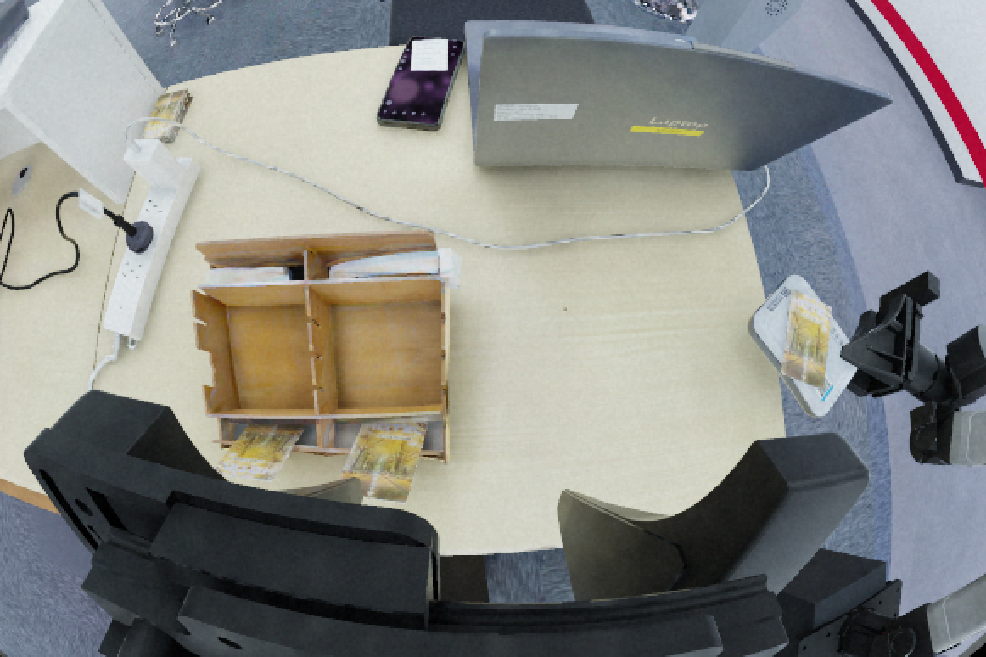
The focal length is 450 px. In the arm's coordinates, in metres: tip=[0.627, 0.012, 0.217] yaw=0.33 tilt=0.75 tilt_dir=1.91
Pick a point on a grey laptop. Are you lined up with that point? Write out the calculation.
Grey laptop: pixel (528, 70)
Spot straight below the gripper: (465, 459)
Gap right in the picture ≈ 0.027 m
Gap up in the picture ≈ 0.246 m
Picture right, in the arm's axes = (cos(yaw), sin(yaw)) = (cos(0.33), sin(0.33)) = (0.946, 0.324)
Picture up, in the arm's axes = (-sin(yaw), cos(yaw)) = (-0.324, 0.946)
Move = gap right × picture right + gap up × picture up = 0.027 × (0.946, 0.324) + 0.246 × (-0.324, 0.946) = (-0.054, 0.241) m
New position = tip + move = (0.627, 0.012) + (-0.054, 0.241) = (0.573, 0.253) m
Distance to move = √((-0.054)² + 0.241²) = 0.247 m
Lined up (within 0.02 m)? 0.247 ≥ 0.02, so no
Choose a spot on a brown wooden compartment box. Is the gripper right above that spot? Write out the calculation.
Brown wooden compartment box: pixel (324, 342)
Spot straight below the gripper: (465, 459)
Gap right in the picture ≈ -0.117 m
Gap up in the picture ≈ 0.085 m
Picture right, in the arm's axes = (cos(yaw), sin(yaw)) = (cos(0.33), sin(0.33)) = (0.946, 0.324)
Picture up, in the arm's axes = (-sin(yaw), cos(yaw)) = (-0.324, 0.946)
Move = gap right × picture right + gap up × picture up = -0.117 × (0.946, 0.324) + 0.085 × (-0.324, 0.946) = (-0.138, 0.043) m
New position = tip + move = (0.627, 0.012) + (-0.138, 0.043) = (0.489, 0.055) m
Distance to move = √((-0.138)² + 0.043²) = 0.145 m
Lined up (within 0.02 m)? 0.145 ≥ 0.02, so no
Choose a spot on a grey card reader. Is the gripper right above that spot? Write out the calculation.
Grey card reader: pixel (810, 398)
Spot straight below the gripper: (465, 459)
Gap right in the picture ≈ 0.307 m
Gap up in the picture ≈ 0.049 m
Picture right, in the arm's axes = (cos(yaw), sin(yaw)) = (cos(0.33), sin(0.33)) = (0.946, 0.324)
Picture up, in the arm's axes = (-sin(yaw), cos(yaw)) = (-0.324, 0.946)
Move = gap right × picture right + gap up × picture up = 0.307 × (0.946, 0.324) + 0.049 × (-0.324, 0.946) = (0.275, 0.146) m
New position = tip + move = (0.627, 0.012) + (0.275, 0.146) = (0.902, 0.158) m
Distance to move = √(0.275² + 0.146²) = 0.311 m
Lined up (within 0.02 m)? 0.311 ≥ 0.02, so no
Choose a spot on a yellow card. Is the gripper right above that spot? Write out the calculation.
Yellow card: pixel (389, 459)
Spot straight below the gripper: (465, 459)
Gap right in the picture ≈ -0.057 m
Gap up in the picture ≈ 0.000 m
Picture right, in the arm's axes = (cos(yaw), sin(yaw)) = (cos(0.33), sin(0.33)) = (0.946, 0.324)
Picture up, in the arm's axes = (-sin(yaw), cos(yaw)) = (-0.324, 0.946)
Move = gap right × picture right + gap up × picture up = -0.057 × (0.946, 0.324) + 0.000 × (-0.324, 0.946) = (-0.054, -0.018) m
New position = tip + move = (0.627, 0.012) + (-0.054, -0.018) = (0.573, -0.006) m
Distance to move = √((-0.054)² + (-0.018)²) = 0.057 m
Lined up (within 0.02 m)? 0.057 ≥ 0.02, so no
